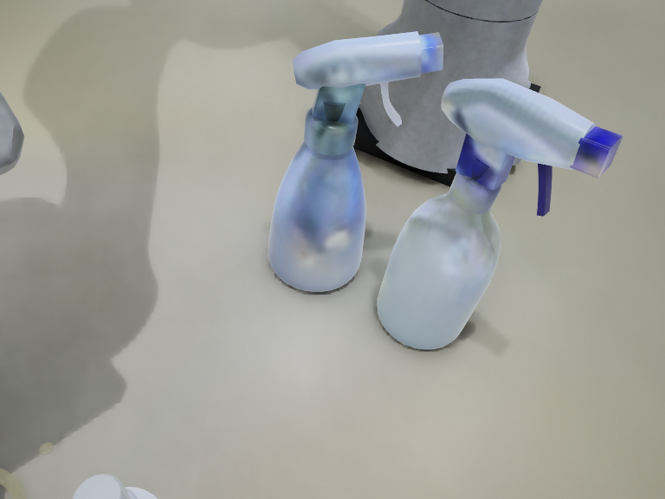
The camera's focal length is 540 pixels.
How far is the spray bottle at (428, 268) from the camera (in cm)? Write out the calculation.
True span ≈ 6.5 cm
Edges: (391, 253), (484, 291)
Span in pixels = √((484 − 391)² + (291 − 253)²) = 100 px
Depth = focal length × true span ÷ span in pixels = 540 × 6.5 ÷ 100 = 35.1 cm
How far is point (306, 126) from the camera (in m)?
0.341
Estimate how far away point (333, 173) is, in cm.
35.2
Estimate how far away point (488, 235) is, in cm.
32.8
